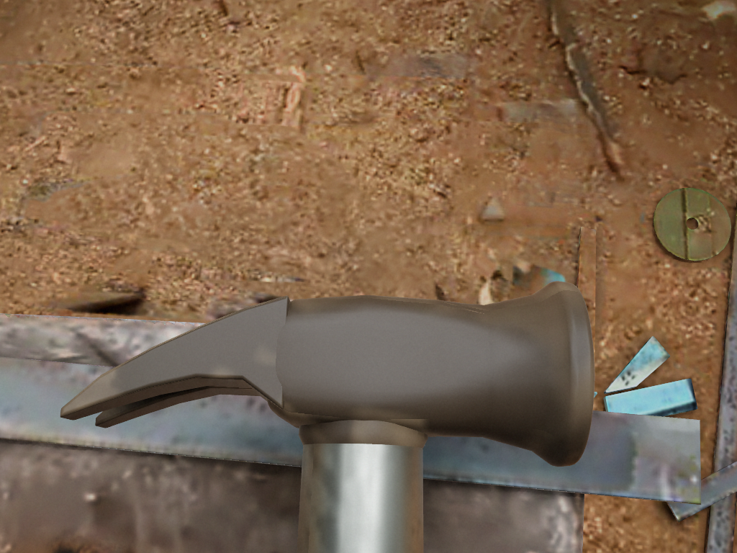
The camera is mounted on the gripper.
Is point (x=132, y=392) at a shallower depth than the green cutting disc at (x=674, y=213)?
Yep
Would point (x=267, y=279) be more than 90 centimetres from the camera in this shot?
Nope
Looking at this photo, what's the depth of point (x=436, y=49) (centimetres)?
72.8 centimetres
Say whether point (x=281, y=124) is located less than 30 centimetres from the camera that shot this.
Nope
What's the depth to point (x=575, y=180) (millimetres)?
703 millimetres
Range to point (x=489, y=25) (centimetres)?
73.6 centimetres
